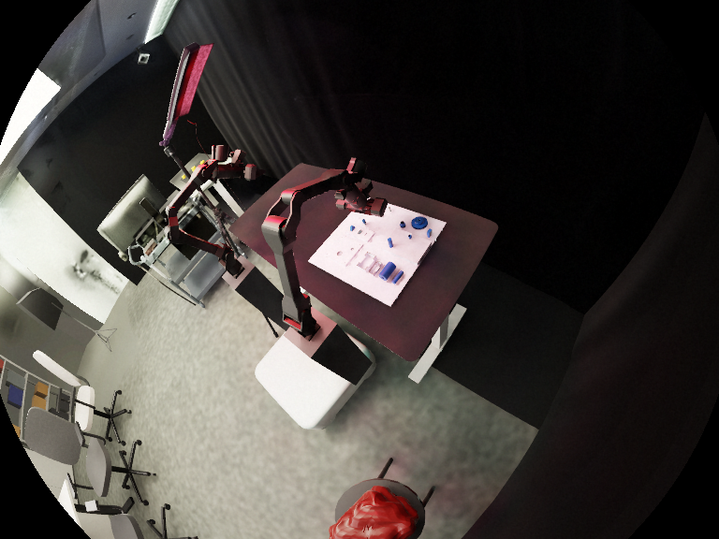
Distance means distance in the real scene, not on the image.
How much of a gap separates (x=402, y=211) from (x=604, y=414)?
1.07 metres

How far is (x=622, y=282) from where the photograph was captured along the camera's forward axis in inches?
30.64

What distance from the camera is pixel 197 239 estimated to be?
0.86 m

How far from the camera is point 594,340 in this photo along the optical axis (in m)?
0.88

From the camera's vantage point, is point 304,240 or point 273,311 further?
point 273,311

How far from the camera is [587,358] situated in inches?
34.15

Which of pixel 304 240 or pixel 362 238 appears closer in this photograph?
pixel 362 238

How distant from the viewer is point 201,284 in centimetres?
206.6

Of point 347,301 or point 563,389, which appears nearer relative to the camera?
point 347,301

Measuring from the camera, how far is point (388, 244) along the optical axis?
89.9 cm

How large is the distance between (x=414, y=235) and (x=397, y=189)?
301 millimetres

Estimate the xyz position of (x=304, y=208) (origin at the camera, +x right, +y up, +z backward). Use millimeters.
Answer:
(-261, 292, -1206)

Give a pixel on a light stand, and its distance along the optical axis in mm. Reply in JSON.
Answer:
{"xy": [189, 52], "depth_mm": 452}

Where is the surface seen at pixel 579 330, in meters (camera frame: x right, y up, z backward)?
(1.322, -0.368, -1.150)

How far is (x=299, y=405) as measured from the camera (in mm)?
1191

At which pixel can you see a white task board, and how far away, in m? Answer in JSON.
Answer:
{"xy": [364, 253], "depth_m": 0.944}

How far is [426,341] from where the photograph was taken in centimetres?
71.3

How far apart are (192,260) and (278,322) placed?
3.686 ft

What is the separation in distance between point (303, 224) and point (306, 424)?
970 mm
